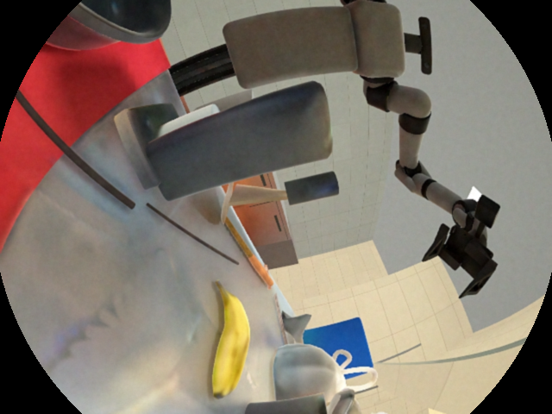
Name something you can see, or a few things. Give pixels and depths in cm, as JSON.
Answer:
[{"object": "long spatula", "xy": [223, 216], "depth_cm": 29.7}, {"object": "yellow banana", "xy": [227, 360], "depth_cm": 17.0}]

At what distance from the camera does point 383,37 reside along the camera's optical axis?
262mm

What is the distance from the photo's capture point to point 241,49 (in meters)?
0.305

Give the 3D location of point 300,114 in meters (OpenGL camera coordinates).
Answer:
(0.019, 0.070, -0.136)

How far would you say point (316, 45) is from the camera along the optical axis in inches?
12.10

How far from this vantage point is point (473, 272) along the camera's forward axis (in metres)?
0.207

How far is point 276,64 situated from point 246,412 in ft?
2.051

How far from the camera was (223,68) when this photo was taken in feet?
1.392

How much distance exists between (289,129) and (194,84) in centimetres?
46.2

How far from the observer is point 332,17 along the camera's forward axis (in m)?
0.259

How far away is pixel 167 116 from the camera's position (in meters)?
0.182

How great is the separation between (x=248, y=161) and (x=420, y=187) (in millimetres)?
558

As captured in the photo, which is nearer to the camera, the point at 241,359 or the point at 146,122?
the point at 146,122

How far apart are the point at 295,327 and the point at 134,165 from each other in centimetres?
70.5

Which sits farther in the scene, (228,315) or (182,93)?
(182,93)

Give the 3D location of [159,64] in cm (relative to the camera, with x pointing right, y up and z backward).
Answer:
(-16.0, 19.7, -18.5)

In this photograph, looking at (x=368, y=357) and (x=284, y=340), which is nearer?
(x=284, y=340)

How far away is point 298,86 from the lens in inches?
5.11
